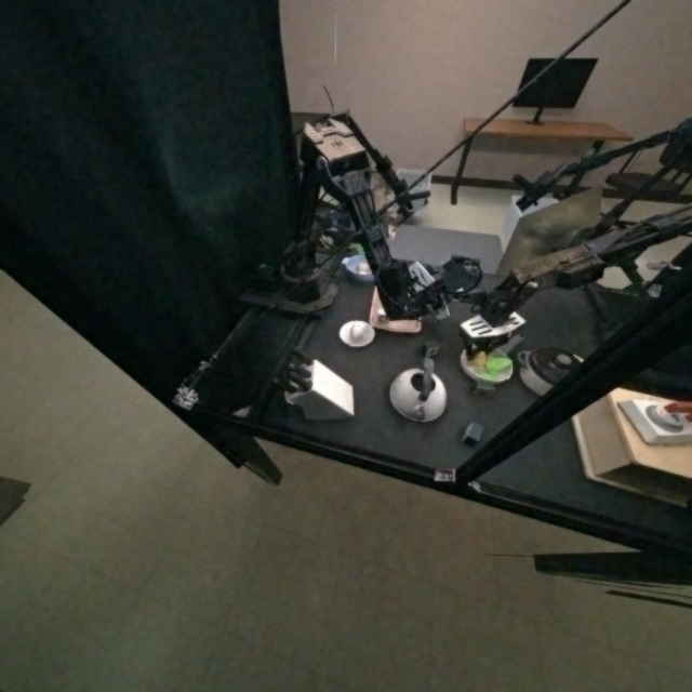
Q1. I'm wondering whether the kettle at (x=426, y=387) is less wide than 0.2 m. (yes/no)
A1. Yes

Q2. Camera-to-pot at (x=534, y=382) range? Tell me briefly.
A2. Around 0.577 m.

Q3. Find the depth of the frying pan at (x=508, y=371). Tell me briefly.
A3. Looks like 0.616 m.

